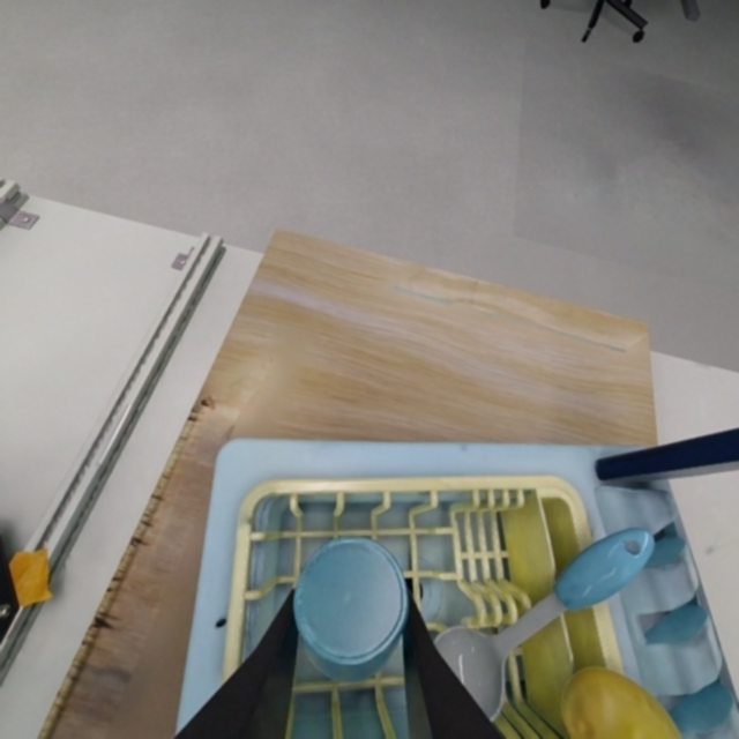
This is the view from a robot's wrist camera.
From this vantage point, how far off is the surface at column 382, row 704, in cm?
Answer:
I'd say 19.9 cm.
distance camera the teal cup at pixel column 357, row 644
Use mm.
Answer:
The teal cup at pixel column 357, row 644 sits about 100 mm away.
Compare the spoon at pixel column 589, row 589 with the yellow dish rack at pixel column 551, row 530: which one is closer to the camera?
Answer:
the spoon
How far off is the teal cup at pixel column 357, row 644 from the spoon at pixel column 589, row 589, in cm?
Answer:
It comes to 13.1 cm.
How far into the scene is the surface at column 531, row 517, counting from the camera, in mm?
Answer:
It's 209 mm away.
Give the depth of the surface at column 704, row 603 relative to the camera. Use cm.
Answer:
The depth is 19.8 cm.
